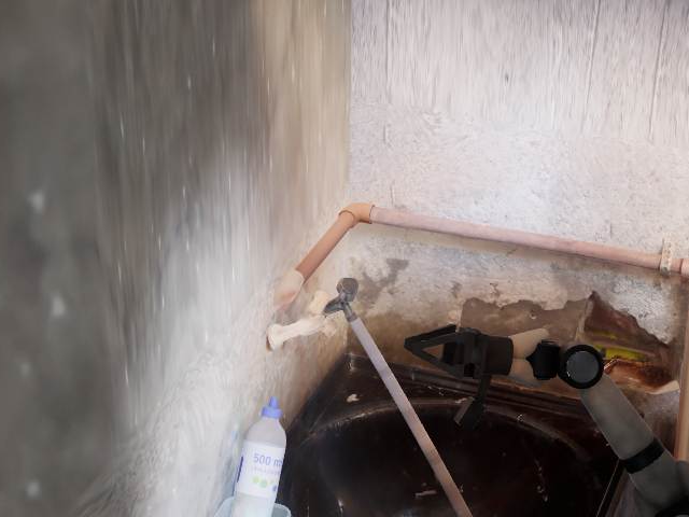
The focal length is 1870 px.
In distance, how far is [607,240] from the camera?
9.349ft

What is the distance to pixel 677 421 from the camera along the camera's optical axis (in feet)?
9.616

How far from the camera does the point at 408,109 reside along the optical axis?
2864 mm

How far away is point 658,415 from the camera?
2959mm

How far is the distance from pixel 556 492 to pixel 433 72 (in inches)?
26.84

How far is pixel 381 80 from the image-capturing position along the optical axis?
9.373ft

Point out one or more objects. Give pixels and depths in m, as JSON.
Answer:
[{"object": "white bottle", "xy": [253, 486], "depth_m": 2.592}, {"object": "pinkish wall pipe", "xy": [489, 229], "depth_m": 2.886}]

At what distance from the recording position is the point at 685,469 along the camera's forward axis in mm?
2684

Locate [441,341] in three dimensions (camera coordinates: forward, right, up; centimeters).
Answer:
(262.2, 13.6, -11.7)

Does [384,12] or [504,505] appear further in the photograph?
[504,505]

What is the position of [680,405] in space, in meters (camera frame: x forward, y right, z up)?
(2.911, 0.524, -0.229)

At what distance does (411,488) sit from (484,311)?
309 mm

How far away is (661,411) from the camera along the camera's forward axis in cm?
295.4

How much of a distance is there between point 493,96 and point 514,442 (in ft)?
1.854

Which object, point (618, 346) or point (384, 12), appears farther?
point (618, 346)

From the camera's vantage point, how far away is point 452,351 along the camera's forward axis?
8.863ft

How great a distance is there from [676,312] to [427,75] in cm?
52.7
